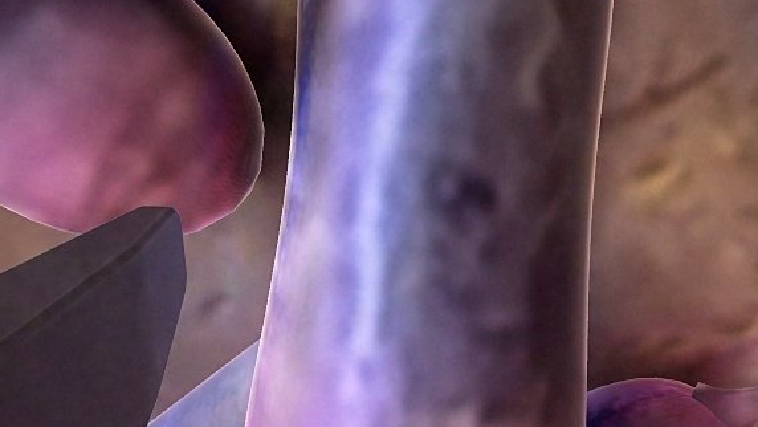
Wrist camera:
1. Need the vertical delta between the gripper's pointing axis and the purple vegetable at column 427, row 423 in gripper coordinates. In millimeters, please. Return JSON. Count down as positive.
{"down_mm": 60}
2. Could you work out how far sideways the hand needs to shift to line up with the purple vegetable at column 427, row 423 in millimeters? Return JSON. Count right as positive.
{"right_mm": -14}
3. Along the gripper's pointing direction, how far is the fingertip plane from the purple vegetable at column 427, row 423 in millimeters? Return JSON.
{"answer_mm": 44}
